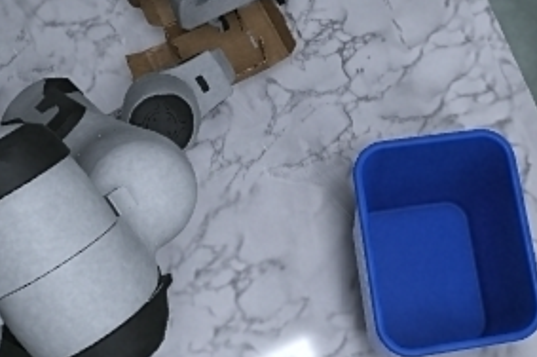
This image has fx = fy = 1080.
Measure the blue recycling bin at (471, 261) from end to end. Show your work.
Physical size ≈ 23.9 cm
Endpoints: (429, 134), (460, 351)
Size in the image = √((460 − 429)² + (351 − 134)²) = 219 px
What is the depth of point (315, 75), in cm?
150.0
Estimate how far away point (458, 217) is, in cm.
144.5
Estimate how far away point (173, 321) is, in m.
1.353
